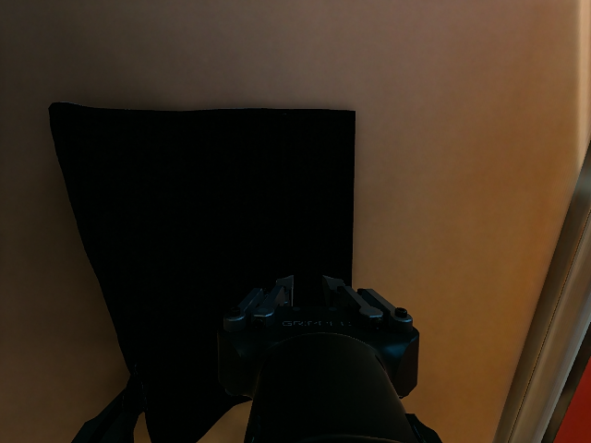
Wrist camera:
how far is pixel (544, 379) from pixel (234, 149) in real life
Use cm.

approximately 79.0 cm

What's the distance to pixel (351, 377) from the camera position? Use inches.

approximately 2.5 in

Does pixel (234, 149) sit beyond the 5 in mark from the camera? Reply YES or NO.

YES

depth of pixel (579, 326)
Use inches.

approximately 19.0 in

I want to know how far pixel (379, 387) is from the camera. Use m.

approximately 0.066 m

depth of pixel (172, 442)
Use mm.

approximately 228 mm

